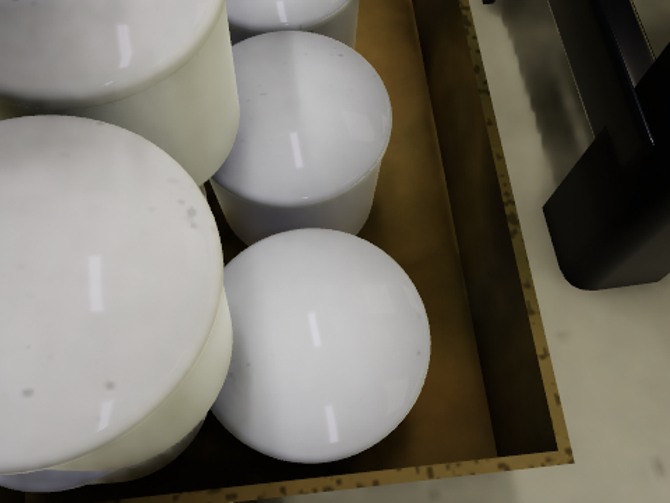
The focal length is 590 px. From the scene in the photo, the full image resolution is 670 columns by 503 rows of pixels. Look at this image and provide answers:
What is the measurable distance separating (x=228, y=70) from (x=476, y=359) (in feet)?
0.63

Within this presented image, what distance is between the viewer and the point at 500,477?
0.965 feet

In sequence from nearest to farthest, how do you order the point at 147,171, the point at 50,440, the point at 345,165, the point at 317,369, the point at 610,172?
the point at 50,440
the point at 147,171
the point at 317,369
the point at 345,165
the point at 610,172

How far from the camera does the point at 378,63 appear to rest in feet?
1.24

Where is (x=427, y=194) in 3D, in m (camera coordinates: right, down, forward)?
(0.054, -0.033, 0.345)

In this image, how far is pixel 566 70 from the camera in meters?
0.38

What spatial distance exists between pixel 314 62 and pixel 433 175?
0.365 ft

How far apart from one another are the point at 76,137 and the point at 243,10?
15.4 centimetres

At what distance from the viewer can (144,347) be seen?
0.14 m

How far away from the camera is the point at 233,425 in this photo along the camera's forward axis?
21.8cm

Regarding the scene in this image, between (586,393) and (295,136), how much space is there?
20.2 cm

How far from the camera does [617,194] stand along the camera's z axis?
0.28m

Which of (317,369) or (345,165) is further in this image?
(345,165)

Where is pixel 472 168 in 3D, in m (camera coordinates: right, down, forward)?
(0.068, -0.041, 0.292)

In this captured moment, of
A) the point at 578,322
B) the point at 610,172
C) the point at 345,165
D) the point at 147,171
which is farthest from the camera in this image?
the point at 578,322

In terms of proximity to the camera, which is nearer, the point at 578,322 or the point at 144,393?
the point at 144,393

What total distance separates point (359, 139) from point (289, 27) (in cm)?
7.2

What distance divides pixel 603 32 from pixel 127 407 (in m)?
0.27

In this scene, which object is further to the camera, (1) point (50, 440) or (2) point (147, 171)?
(2) point (147, 171)

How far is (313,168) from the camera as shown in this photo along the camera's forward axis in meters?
0.25

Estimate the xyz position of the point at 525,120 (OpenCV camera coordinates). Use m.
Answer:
(0.120, -0.082, 0.370)

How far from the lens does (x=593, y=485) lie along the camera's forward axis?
29.3 centimetres

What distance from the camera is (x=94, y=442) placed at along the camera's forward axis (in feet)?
0.44
